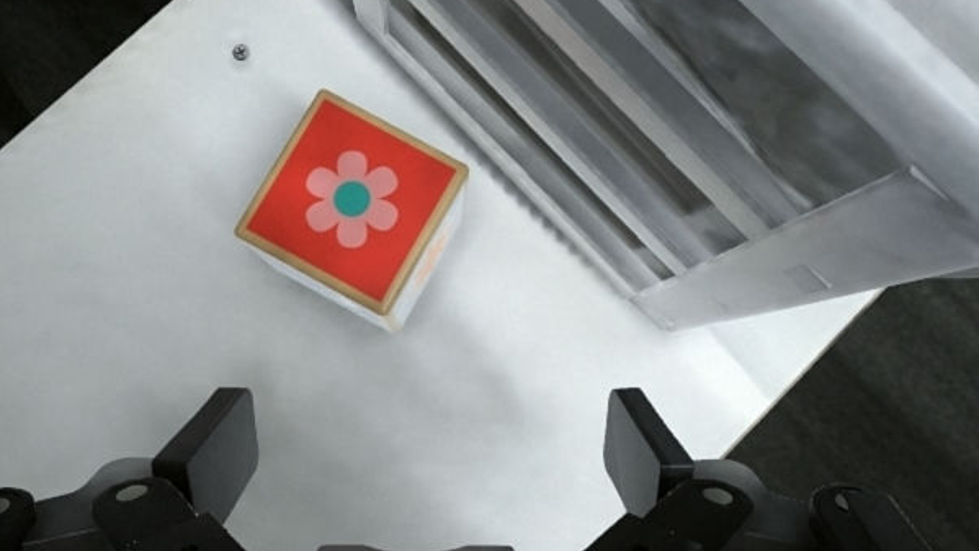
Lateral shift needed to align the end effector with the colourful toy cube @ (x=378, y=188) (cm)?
It's 1.9 cm to the left.
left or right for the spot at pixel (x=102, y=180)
Left, as far as I can tell.
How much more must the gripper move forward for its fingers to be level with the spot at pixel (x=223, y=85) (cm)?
Close to 13.7 cm.
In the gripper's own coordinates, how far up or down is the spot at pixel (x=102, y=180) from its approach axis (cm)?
Shift 4.0 cm up.
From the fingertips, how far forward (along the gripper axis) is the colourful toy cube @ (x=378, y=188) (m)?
Close to 0.062 m.
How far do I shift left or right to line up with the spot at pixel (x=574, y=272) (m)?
My estimate is 0.055 m to the right.
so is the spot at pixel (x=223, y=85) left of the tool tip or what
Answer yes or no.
Yes.
